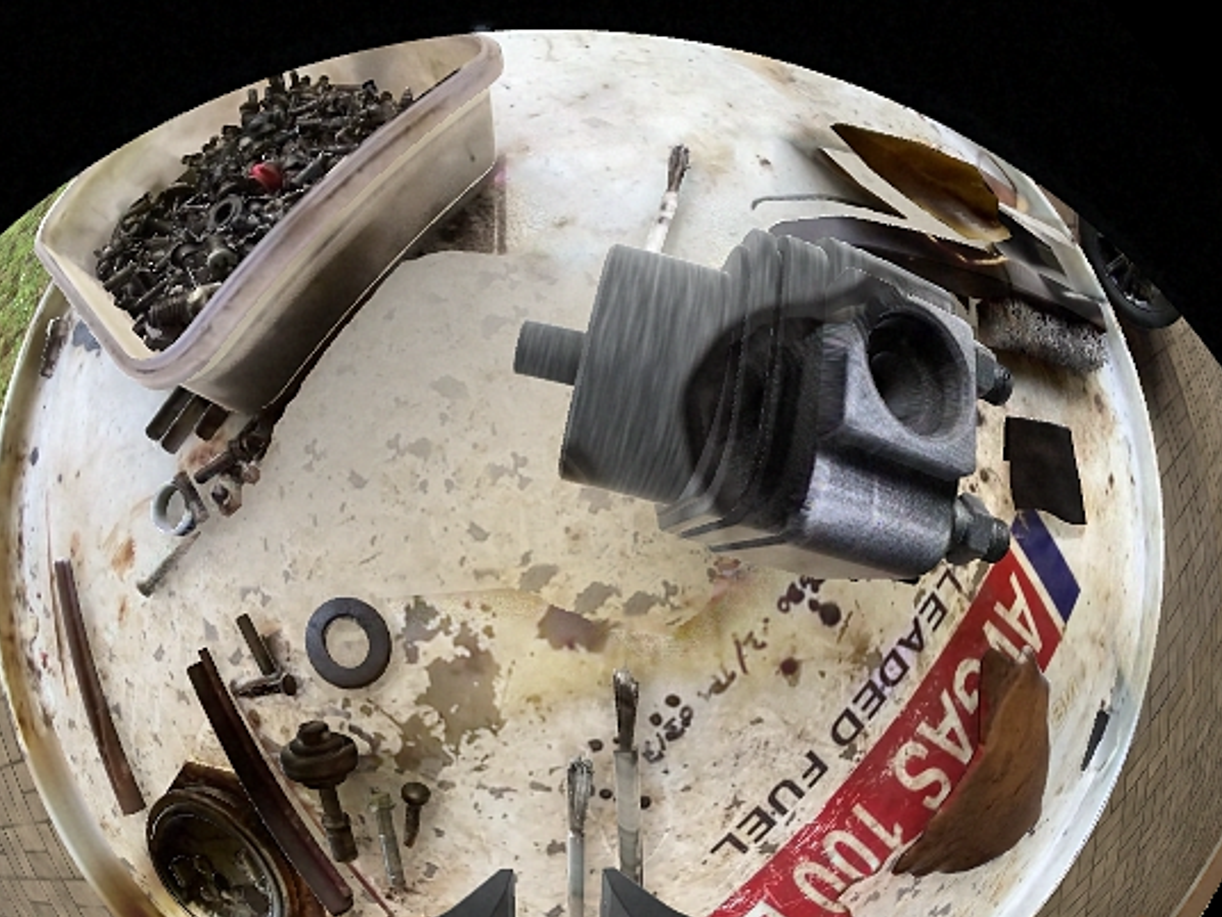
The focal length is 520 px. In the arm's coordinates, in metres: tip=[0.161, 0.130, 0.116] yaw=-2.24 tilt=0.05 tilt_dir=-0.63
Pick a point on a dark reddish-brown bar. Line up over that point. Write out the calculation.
Dark reddish-brown bar: pixel (245, 763)
Going straight down, the gripper lands at: (556, 793)
Offset right in the image ≈ -0.103 m
Offset up in the image ≈ 0.004 m
Image right, in the arm's axes = (cos(yaw), sin(yaw)) = (cos(-2.24), sin(-2.24)) = (-0.620, -0.784)
Image up, in the arm's axes = (-sin(yaw), cos(yaw)) = (0.784, -0.620)
Move = offset right · image right + offset up · image up = -0.103 · (-0.620, -0.784) + 0.004 · (0.784, -0.620) = (0.067, 0.078) m
Target = tip + move = (0.161, 0.130) + (0.067, 0.078) = (0.228, 0.208) m
Distance to move = √(0.067² + 0.078²) = 0.103 m
Lined up to begin with (within 0.02 m)? 0.103 ≥ 0.02, so no
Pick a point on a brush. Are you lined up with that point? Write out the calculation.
Brush: pixel (678, 165)
Going straight down, the gripper lands at: (556, 793)
Offset right in the image ≈ 0.047 m
Offset up in the image ≈ 0.221 m
Image right, in the arm's axes = (cos(yaw), sin(yaw)) = (cos(-2.24), sin(-2.24)) = (-0.620, -0.784)
Image up, in the arm's axes = (-sin(yaw), cos(yaw)) = (0.784, -0.620)
Move = offset right · image right + offset up · image up = 0.047 · (-0.620, -0.784) + 0.221 · (0.784, -0.620) = (0.144, -0.174) m
Target = tip + move = (0.161, 0.130) + (0.144, -0.174) = (0.305, -0.044) m
Distance to move = √(0.144² + (-0.174)²) = 0.226 m
Lined up (within 0.02 m)? 0.226 ≥ 0.02, so no
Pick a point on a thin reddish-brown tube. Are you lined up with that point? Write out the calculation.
Thin reddish-brown tube: pixel (87, 674)
Going straight down, the gripper lands at: (556, 793)
Offset right in the image ≈ -0.185 m
Offset up in the image ≈ 0.024 m
Image right, in the arm's axes = (cos(yaw), sin(yaw)) = (cos(-2.24), sin(-2.24)) = (-0.620, -0.784)
Image up, in the arm's axes = (-sin(yaw), cos(yaw)) = (0.784, -0.620)
Move = offset right · image right + offset up · image up = -0.185 · (-0.620, -0.784) + 0.024 · (0.784, -0.620) = (0.134, 0.130) m
Target = tip + move = (0.161, 0.130) + (0.134, 0.130) = (0.295, 0.260) m
Distance to move = √(0.134² + 0.130²) = 0.187 m
Lined up (within 0.02 m)? 0.187 ≥ 0.02, so no
